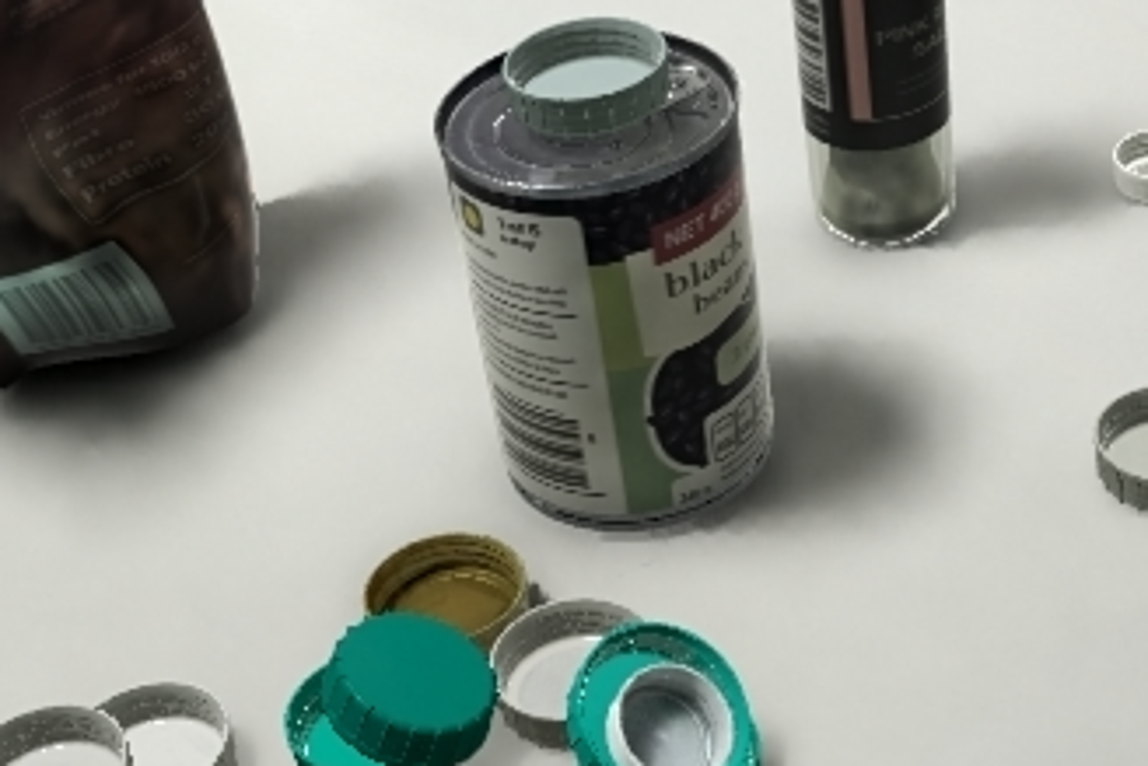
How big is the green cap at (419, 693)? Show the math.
True size ~ 3.8 cm
Edge pixels: (329, 664), (489, 717)
Size in the image = sqrt((489 - 329)**2 + (717 - 664)**2) = 169 px
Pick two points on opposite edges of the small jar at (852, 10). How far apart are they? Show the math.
True size ~ 4.3 cm
Edge pixels: (791, 16), (944, 2)
Size in the image = sqrt((944 - 791)**2 + (16 - 2)**2) = 154 px
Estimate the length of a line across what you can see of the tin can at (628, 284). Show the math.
True size ~ 7.1 cm
Edge pixels: (472, 302), (755, 270)
Size in the image = sqrt((755 - 472)**2 + (302 - 270)**2) = 285 px
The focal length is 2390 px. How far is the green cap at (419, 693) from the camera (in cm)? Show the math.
Distance = focal length * true size / size in the image = 2390 * 3.8 / 169 = 53.7 cm
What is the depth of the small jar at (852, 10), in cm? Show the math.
Distance = focal length * true size / size in the image = 2390 * 4.3 / 154 = 66.7 cm
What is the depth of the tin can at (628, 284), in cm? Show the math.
Distance = focal length * true size / size in the image = 2390 * 7.1 / 285 = 59.5 cm
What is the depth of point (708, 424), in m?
0.601
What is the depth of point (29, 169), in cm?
67.0
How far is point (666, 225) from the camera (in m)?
0.565
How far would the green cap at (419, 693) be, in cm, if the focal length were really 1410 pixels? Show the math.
Distance = focal length * true size / size in the image = 1410 * 3.8 / 169 = 31.7 cm
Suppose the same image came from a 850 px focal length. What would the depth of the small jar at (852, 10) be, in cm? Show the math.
Distance = focal length * true size / size in the image = 850 * 4.3 / 154 = 23.7 cm
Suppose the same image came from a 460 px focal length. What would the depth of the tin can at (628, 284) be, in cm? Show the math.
Distance = focal length * true size / size in the image = 460 * 7.1 / 285 = 11.5 cm
